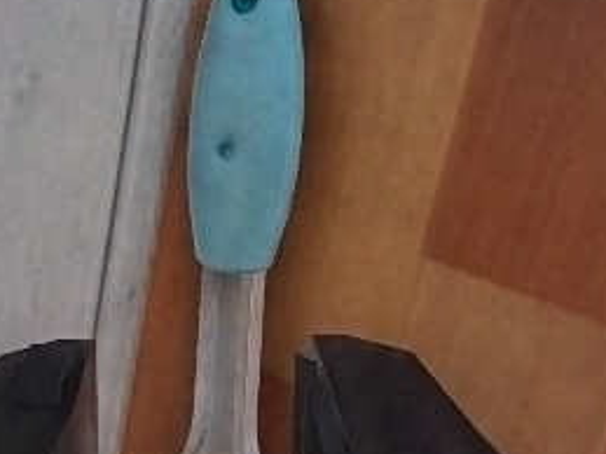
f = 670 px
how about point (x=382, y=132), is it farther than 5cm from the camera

Yes.

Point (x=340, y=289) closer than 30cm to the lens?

Yes.

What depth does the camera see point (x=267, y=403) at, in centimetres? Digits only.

12.4

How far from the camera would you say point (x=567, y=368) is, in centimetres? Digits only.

10.0

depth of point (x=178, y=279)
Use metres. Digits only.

0.127

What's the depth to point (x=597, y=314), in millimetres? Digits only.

96

